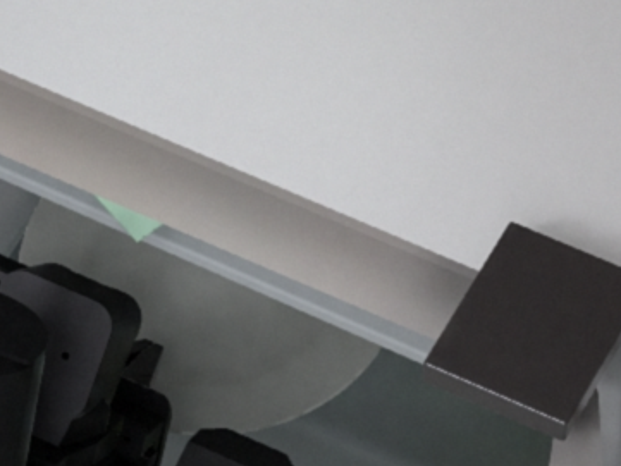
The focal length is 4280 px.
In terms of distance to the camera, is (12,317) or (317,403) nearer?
(12,317)

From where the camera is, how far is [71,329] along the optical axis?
157.9cm

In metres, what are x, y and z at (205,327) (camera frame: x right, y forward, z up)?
(-0.042, 1.735, -0.038)

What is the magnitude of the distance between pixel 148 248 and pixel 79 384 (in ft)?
0.60

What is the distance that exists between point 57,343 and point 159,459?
88 mm

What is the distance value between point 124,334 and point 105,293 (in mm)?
17

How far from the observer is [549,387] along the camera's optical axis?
1.15 meters

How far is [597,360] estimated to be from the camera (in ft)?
3.80

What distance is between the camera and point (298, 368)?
1.72 meters

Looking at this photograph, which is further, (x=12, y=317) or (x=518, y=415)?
(x=12, y=317)

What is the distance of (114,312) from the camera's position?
157.9 cm

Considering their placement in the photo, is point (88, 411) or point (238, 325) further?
point (238, 325)

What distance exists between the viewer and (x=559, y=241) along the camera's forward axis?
1182mm

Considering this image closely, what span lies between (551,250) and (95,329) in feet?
1.39

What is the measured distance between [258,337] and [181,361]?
0.109 feet

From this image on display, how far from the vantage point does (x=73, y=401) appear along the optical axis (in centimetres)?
158.1

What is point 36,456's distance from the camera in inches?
62.10

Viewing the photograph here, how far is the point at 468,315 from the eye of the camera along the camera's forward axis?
3.826 feet

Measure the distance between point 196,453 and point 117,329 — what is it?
61 mm

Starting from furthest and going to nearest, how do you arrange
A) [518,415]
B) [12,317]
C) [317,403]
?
[317,403] > [12,317] > [518,415]

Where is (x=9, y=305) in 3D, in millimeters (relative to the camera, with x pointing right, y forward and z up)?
(-107, 1529, -26)

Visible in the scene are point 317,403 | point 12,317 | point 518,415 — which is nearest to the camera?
point 518,415

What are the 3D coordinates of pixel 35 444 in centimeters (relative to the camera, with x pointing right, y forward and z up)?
(-10.2, 158.4, -7.8)
